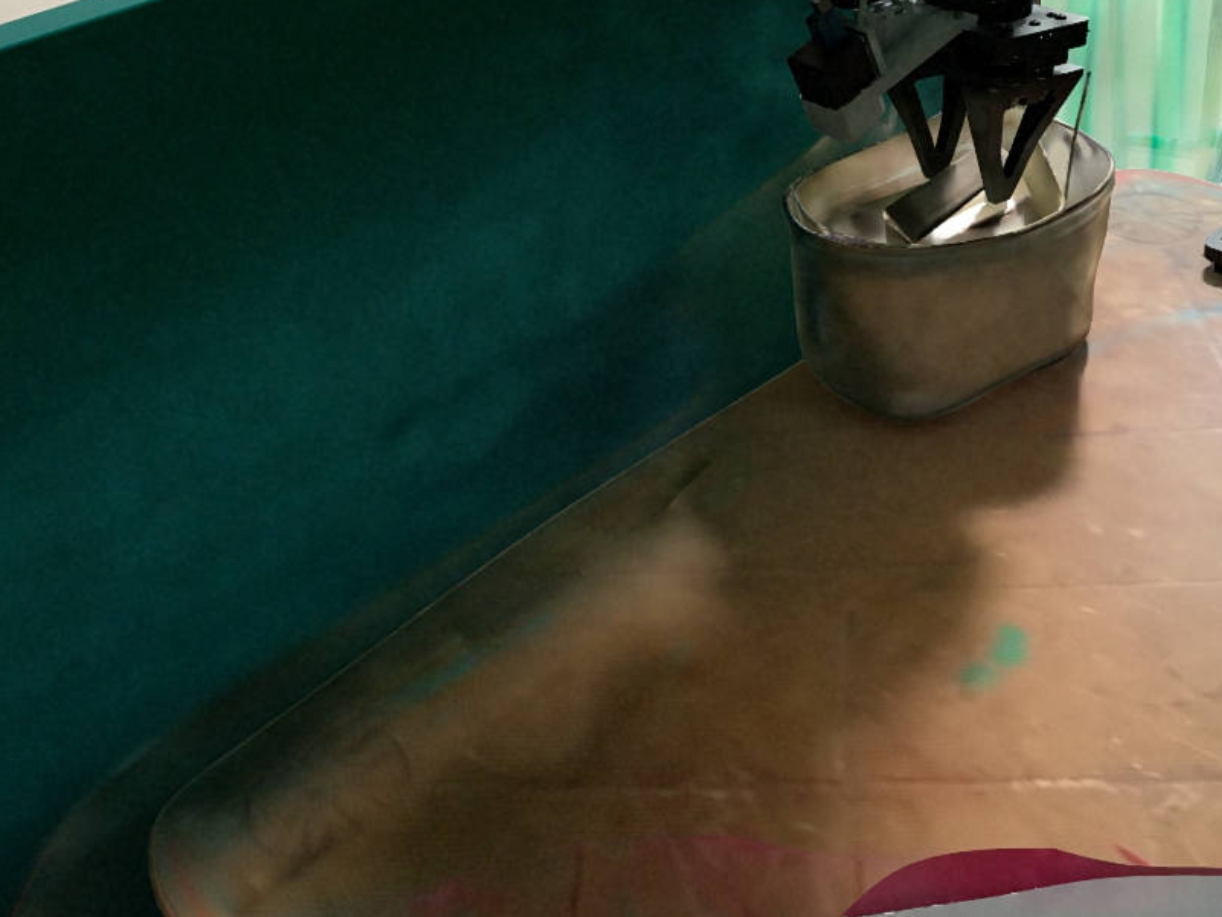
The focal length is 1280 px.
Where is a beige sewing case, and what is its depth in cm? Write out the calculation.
Position in the image: (898, 314)
Edge pixels: (795, 311), (1099, 258)
Size in the image = √((1099 - 795)² + (311 - 258)²) = 309 px
Real size ≈ 17.4 cm
Depth = focal length × real size / size in the image = 1280 × 17.4 / 309 = 72.1 cm
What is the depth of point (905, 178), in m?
0.783
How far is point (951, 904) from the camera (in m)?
0.388
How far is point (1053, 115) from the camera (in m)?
0.683
